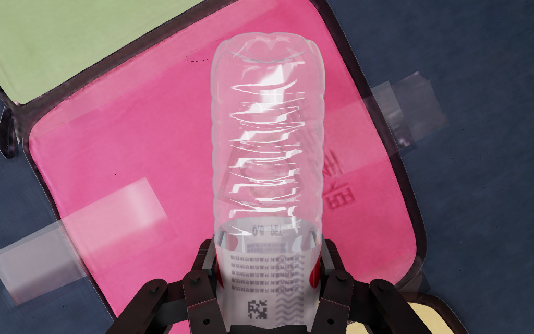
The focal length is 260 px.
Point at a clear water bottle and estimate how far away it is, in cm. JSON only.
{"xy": [254, 121], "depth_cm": 12.2}
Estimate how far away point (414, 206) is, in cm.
23.2
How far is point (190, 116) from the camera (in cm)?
23.2
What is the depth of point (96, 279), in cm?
25.1
